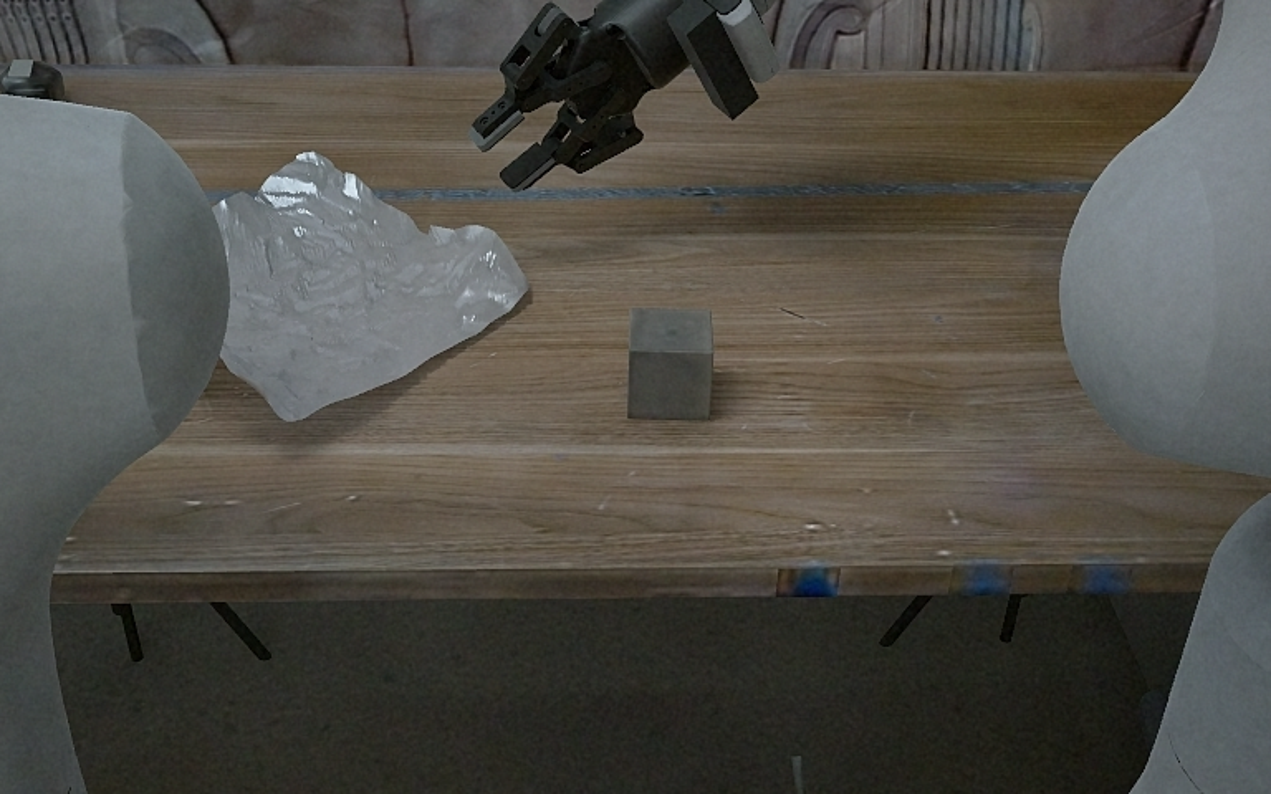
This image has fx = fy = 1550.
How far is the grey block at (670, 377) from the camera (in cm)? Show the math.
Actual span: about 7.4 cm
Edge pixels: (670, 308), (670, 420)
Span in pixels = 420 - 308 = 112 px
Depth = focal length * actual span / span in pixels = 1550 * 7.4 / 112 = 102.4 cm
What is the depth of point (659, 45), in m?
1.067
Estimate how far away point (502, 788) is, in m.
1.829
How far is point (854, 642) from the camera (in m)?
2.051
